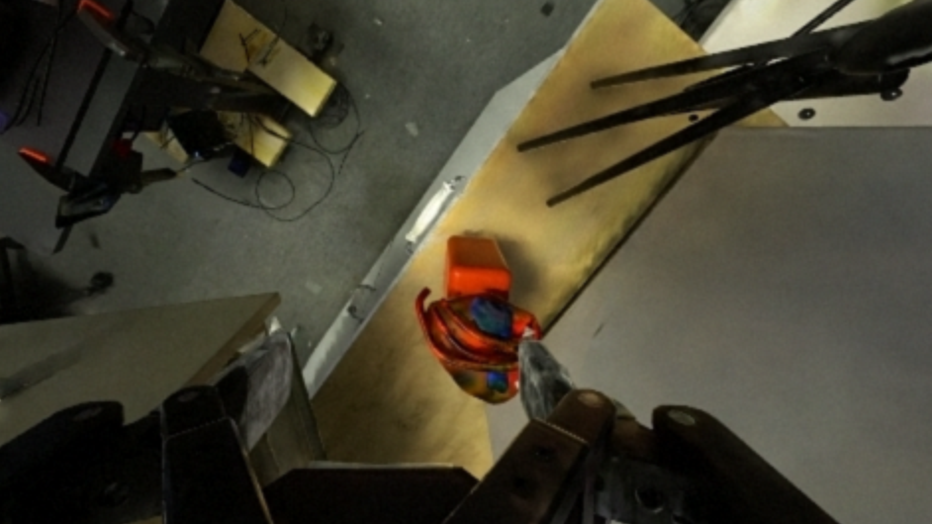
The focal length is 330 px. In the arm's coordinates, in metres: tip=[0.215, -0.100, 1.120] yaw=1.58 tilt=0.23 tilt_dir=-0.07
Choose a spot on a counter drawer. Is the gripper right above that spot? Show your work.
Counter drawer: pixel (424, 220)
Spot straight below the gripper: (435, 153)
Gap right in the picture ≈ -0.007 m
Gap up in the picture ≈ -0.032 m
Picture right, in the arm's axes = (cos(yaw), sin(yaw)) = (cos(1.58), sin(1.58)) = (-0.009, 1.000)
Picture up, in the arm's axes = (-sin(yaw), cos(yaw)) = (-1.000, -0.009)
Move = gap right × picture right + gap up × picture up = -0.007 × (-0.009, 1.000) + (-0.032) × (-1.000, -0.009) = (0.032, -0.007) m
New position = tip + move = (0.215, -0.100) + (0.032, -0.007) = (0.247, -0.107) m
Distance to move = √(0.032² + (-0.007)²) = 0.033 m
Lined up (within 0.02 m)? 0.033 ≥ 0.02, so no
